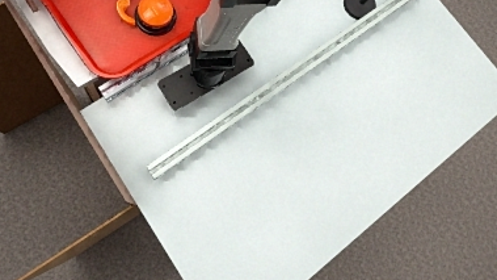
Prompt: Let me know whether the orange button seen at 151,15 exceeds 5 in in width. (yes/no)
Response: no

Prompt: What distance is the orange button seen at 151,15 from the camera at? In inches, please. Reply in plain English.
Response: About 28.9 in.

